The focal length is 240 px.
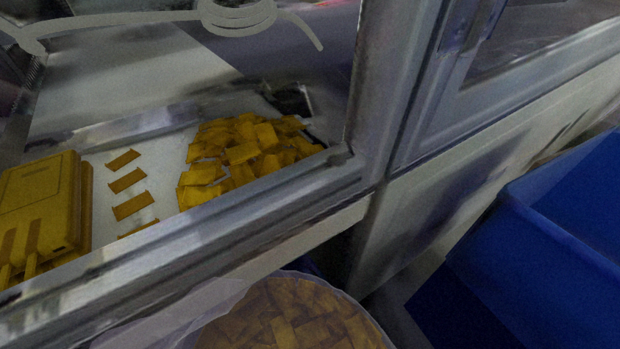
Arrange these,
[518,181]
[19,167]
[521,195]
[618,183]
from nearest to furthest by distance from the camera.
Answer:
1. [19,167]
2. [518,181]
3. [521,195]
4. [618,183]

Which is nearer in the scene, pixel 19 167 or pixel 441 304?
pixel 19 167

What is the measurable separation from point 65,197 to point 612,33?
84.3 cm

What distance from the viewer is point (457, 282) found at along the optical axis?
0.53 meters

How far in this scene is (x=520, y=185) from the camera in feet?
1.42

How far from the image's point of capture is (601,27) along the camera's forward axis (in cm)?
41.5

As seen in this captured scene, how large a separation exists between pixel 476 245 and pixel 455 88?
323 mm

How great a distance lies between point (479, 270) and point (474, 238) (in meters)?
0.07

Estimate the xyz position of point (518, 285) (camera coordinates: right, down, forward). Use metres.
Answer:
(0.320, 0.173, 0.410)

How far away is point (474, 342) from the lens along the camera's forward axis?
54.7 centimetres

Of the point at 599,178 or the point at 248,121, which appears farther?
the point at 599,178

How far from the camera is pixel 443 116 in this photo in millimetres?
278

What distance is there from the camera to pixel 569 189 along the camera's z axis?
0.61 m

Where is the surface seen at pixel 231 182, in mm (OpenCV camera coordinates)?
(-93, 8, 259)

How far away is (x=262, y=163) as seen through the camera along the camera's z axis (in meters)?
0.28

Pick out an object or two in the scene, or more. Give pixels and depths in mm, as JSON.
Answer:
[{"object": "crate", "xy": [451, 303], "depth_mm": 568}]

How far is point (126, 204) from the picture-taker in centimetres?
23.3

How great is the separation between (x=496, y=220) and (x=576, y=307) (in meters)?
0.13
